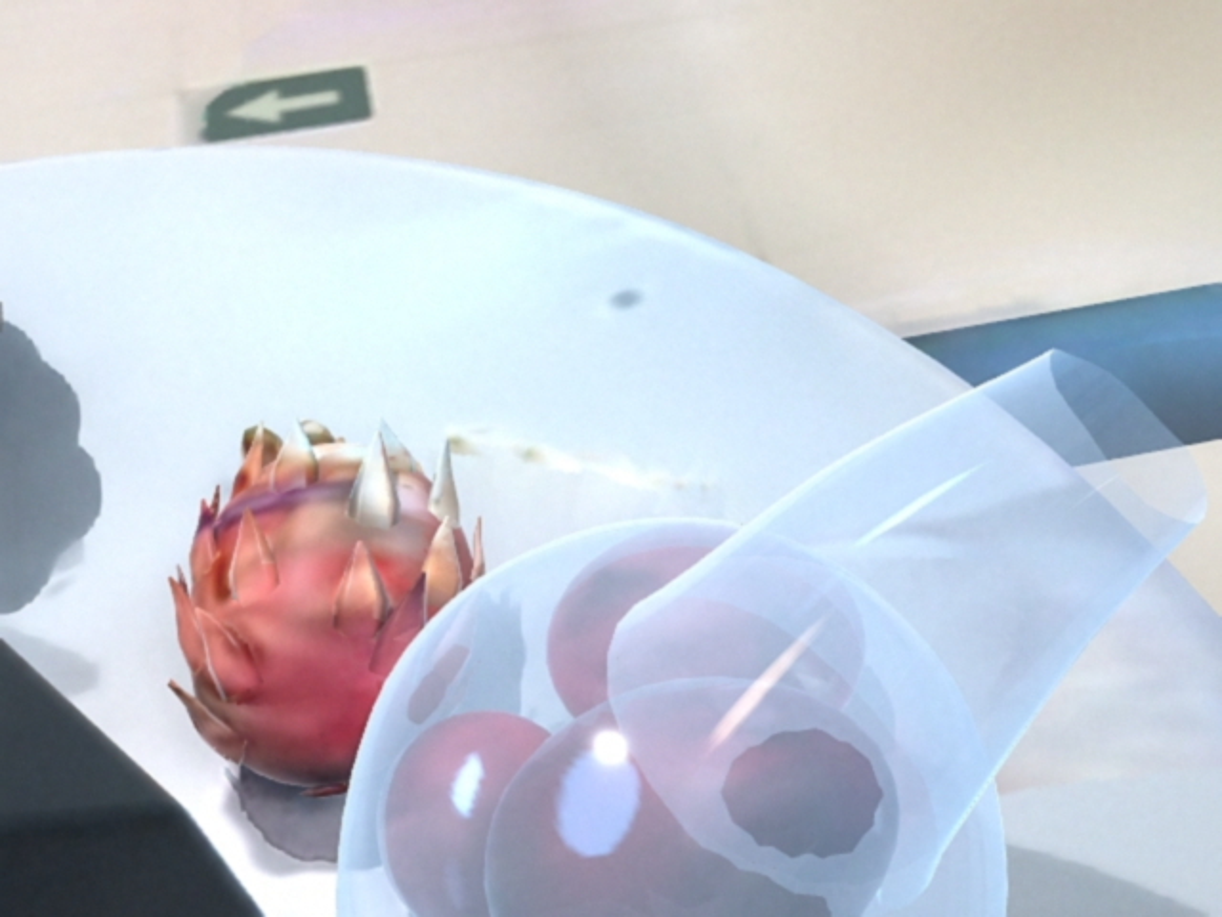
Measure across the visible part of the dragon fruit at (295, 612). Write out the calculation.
Actual span ≈ 12.7 cm
Endpoints: (211, 748), (401, 443)
Span in pixels = √((401 - 211)² + (748 - 443)²) = 359 px
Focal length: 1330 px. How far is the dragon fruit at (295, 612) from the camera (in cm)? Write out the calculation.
Depth = focal length × actual span / span in pixels = 1330 × 12.7 / 359 = 47.1 cm
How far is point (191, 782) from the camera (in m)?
0.485
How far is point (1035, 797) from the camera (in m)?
0.470
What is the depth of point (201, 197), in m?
0.699
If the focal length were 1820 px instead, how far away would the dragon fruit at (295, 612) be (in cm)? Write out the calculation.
Depth = focal length × actual span / span in pixels = 1820 × 12.7 / 359 = 64.4 cm
